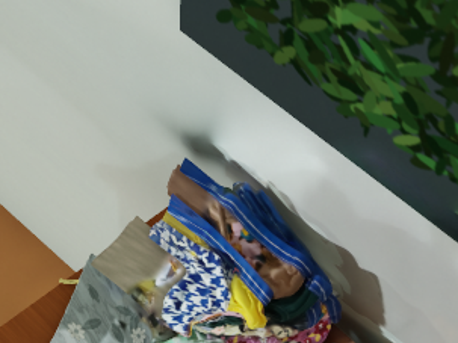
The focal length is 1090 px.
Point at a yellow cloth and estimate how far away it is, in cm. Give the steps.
Position in the image: (251, 305)
Endpoints: (231, 287), (261, 327)
Span in the image = sqrt((261 - 231)**2 + (327 - 287)**2) = 50 px
True span ~ 7.8 cm
Distance = focal length * true span / span in the image = 1090 * 7.8 / 50 = 170.0 cm
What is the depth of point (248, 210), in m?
1.740
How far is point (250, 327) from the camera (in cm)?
168.3
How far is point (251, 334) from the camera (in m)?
1.719
